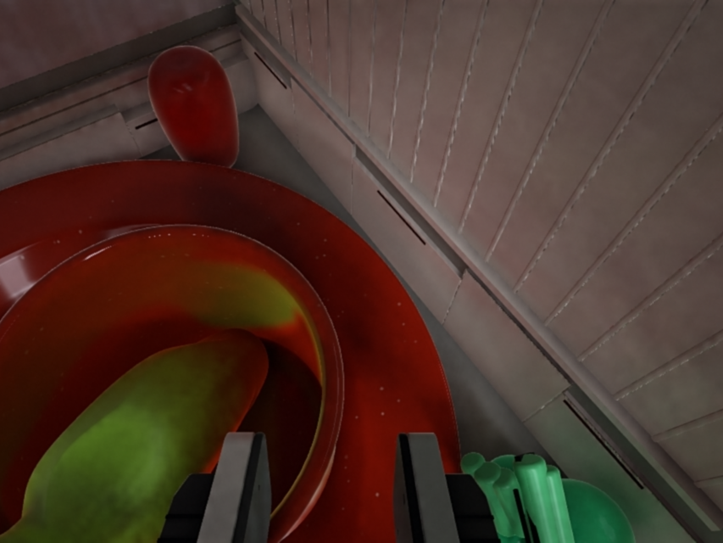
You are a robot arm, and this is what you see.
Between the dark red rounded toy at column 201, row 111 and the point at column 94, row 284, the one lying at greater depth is the dark red rounded toy at column 201, row 111.
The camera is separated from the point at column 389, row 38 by 14.7 centimetres.
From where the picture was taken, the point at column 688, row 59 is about 8.2 centimetres away.
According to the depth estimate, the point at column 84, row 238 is 21.6 centimetres from the camera.
